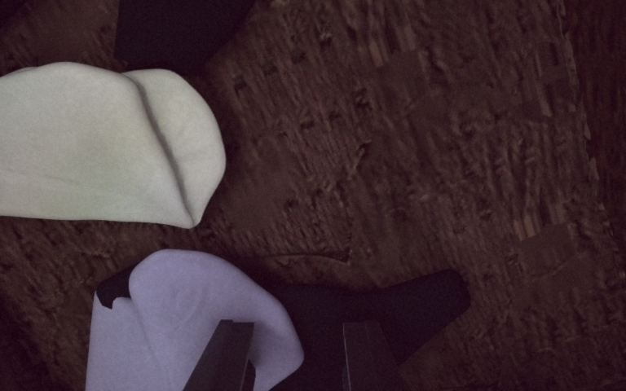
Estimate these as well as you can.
> which is deeper the spot at pixel column 186, row 50 or the spot at pixel column 458, row 216
The spot at pixel column 458, row 216
> Which sits closer to the camera, the spot at pixel column 381, row 308 or the cream sock at column 126, row 151, in this frame?
The cream sock at column 126, row 151
> Could you tell me how far apart the spot at pixel column 543, row 111 and the spot at pixel column 16, row 129 really are?
Roughly 18.1 centimeters
> I want to know how far the cream sock at column 126, row 151 is from the spot at pixel column 122, row 193.
Roughly 1.9 centimeters
> I need to know: is the spot at pixel column 16, row 129 over 42 centimeters from the camera?
Nope
